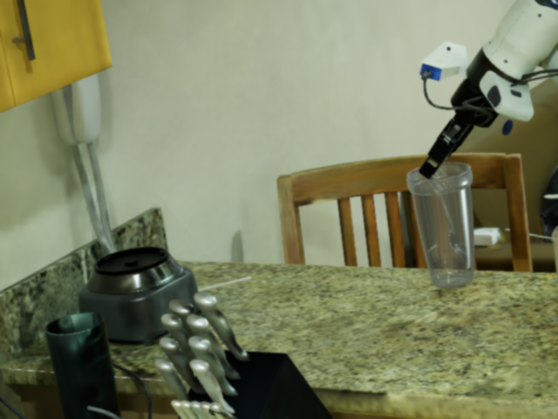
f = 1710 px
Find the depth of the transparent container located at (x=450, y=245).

268 centimetres

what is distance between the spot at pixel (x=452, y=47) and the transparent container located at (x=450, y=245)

31 centimetres

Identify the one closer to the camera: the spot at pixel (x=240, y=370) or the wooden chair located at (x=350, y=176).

the spot at pixel (x=240, y=370)

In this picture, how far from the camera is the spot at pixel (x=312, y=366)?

248 centimetres

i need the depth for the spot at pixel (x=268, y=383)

223 centimetres

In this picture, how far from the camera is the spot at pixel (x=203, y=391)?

226 centimetres

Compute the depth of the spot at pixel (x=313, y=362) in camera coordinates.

250 centimetres

